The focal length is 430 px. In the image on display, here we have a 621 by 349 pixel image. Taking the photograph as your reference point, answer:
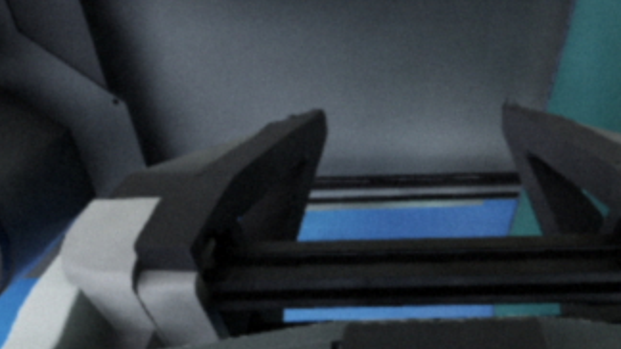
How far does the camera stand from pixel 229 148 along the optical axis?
0.120 m

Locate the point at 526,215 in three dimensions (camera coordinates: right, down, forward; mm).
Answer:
(171, 32, 310)

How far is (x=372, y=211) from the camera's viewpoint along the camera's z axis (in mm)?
346

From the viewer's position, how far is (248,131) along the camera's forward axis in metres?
0.335

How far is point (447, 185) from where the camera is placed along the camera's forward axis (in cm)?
31.8

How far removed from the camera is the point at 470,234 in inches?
13.37

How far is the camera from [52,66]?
0.958ft

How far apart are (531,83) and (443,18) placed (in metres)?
0.085

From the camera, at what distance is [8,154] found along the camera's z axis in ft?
0.908

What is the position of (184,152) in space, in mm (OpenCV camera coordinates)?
(-88, -19, 351)

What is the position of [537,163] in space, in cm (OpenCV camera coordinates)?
(7.6, -0.3, 12.9)

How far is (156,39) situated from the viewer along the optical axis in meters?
0.306

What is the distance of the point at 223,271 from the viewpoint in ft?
0.300

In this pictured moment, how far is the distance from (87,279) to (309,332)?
0.048 m
